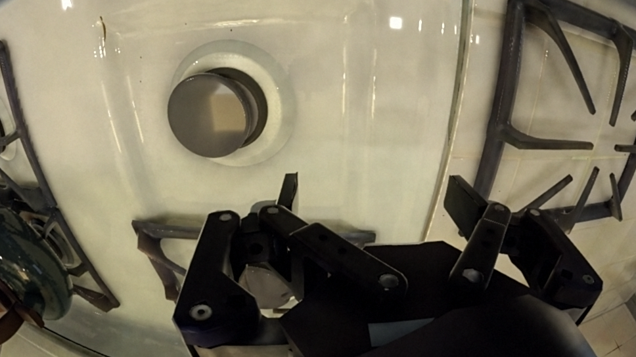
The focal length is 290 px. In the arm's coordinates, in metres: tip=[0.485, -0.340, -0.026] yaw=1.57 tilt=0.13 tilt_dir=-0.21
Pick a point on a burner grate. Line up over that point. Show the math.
Burner grate: pixel (573, 13)
Where the gripper would land: (359, 132)
Offset right in the image: about 0.166 m
Offset up in the image: about 0.124 m
Image right, in the arm's axes = (cos(yaw), sin(yaw)) = (cos(1.57), sin(1.57)) = (0.001, 1.000)
Image up, in the arm's axes = (-sin(yaw), cos(yaw)) = (-1.000, 0.001)
Move = offset right * image right + offset up * image up = 0.166 * (0.001, 1.000) + 0.124 * (-1.000, 0.001) = (-0.124, 0.166) m
Target = tip + move = (0.485, -0.340) + (-0.124, 0.166) = (0.361, -0.174) m
Distance to move = sqrt((-0.124)^2 + 0.166^2) = 0.207 m
Lined up already (within 0.02 m)? 0.207 >= 0.02, so no
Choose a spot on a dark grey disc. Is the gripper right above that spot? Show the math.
Dark grey disc: pixel (218, 129)
Where the gripper would land: (359, 132)
Offset right in the image: about -0.112 m
Offset up in the image: about 0.006 m
Image right, in the arm's axes = (cos(yaw), sin(yaw)) = (cos(1.57), sin(1.57)) = (0.001, 1.000)
Image up, in the arm's axes = (-sin(yaw), cos(yaw)) = (-1.000, 0.001)
Move = offset right * image right + offset up * image up = -0.112 * (0.001, 1.000) + 0.006 * (-1.000, 0.001) = (-0.006, -0.112) m
Target = tip + move = (0.485, -0.340) + (-0.006, -0.112) = (0.479, -0.452) m
Distance to move = sqrt((-0.006)^2 + (-0.112)^2) = 0.112 m
Lined up (within 0.02 m)? 0.112 >= 0.02, so no
